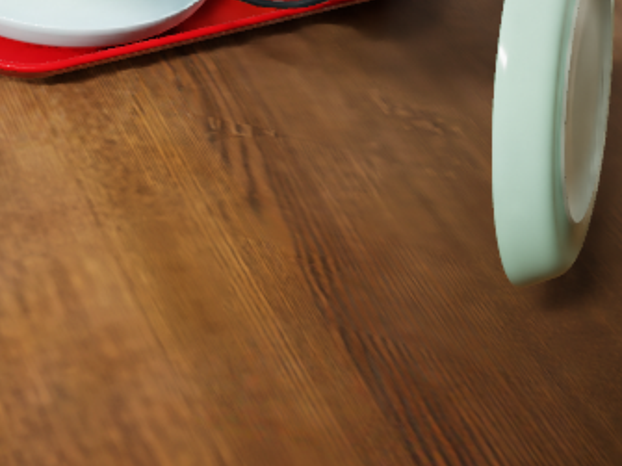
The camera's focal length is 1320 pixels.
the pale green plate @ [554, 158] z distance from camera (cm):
52.9
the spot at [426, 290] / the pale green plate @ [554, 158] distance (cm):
13.2
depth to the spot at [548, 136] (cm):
51.9
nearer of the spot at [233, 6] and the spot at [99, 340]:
spot at [99, 340]
